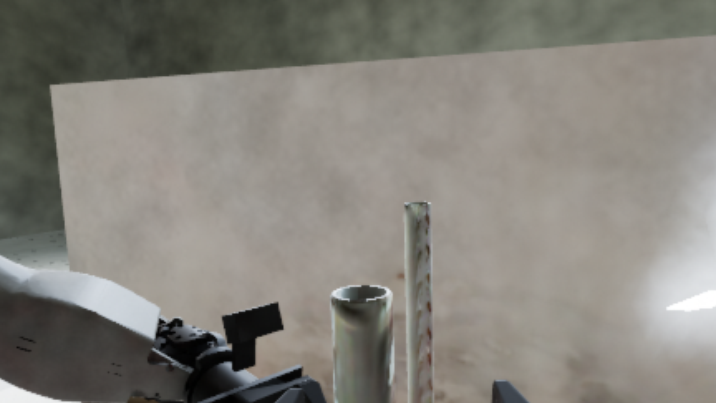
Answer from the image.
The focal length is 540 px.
Of the point at [352, 302] and the point at [14, 314], the one in front from the camera's view is the point at [352, 302].
Seen from the camera, the point at [108, 320] lies at a depth of 49.4 centimeters.
The point at [50, 304] lies at roughly 48.0 centimeters from the camera.
From where the picture was taken, the point at [189, 350] is about 53.7 centimeters away.
Along the camera's viewing axis, the point at [2, 330] is 47.4 centimeters out.
From where the picture was taken, the point at [168, 390] is about 51.6 centimeters away.
